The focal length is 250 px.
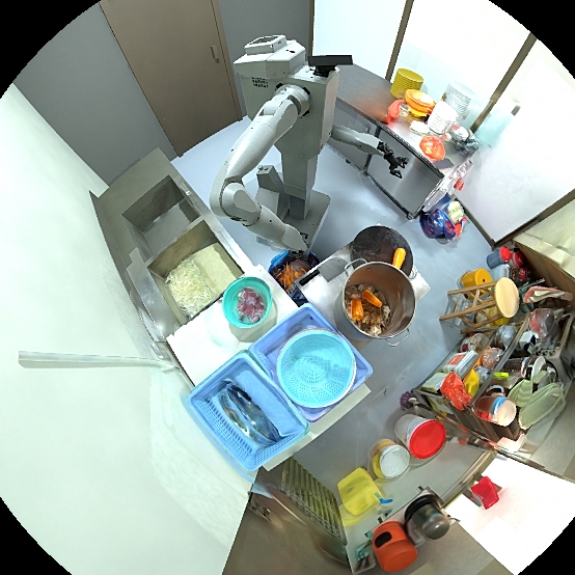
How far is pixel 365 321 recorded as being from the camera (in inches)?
42.31

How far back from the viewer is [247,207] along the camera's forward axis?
28.94 inches

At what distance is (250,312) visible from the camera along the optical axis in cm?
107.9

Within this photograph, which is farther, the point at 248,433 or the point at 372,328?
the point at 372,328

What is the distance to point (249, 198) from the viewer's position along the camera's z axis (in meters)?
0.733

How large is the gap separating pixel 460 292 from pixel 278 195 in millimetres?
1676

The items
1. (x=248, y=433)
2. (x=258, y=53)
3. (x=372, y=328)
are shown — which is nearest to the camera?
(x=258, y=53)

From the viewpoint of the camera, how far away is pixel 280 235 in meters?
0.921

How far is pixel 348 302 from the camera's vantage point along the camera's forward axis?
1.159 m

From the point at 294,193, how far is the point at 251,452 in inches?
58.65

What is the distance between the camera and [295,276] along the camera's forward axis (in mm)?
1616

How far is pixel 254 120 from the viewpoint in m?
0.720

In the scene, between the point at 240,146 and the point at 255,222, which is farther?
the point at 255,222

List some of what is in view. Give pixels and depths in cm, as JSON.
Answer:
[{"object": "red plastic bag", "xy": [456, 396], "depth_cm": 109.0}, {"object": "whole grey fish", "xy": [243, 405], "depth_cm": 94.3}, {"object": "blue basket", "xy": [261, 385], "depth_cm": 97.2}, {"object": "steel stock pot", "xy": [374, 274], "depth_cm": 105.2}, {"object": "white bucket", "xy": [415, 439], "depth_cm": 130.4}, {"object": "light blue colander", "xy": [308, 358], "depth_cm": 104.1}]

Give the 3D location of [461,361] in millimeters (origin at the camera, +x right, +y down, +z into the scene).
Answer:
(1315, 550, 1466)

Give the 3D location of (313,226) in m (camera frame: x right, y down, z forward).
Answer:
(0.201, -0.467, 1.836)

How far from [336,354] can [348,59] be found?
3.947 ft

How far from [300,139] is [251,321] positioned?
89.2 cm
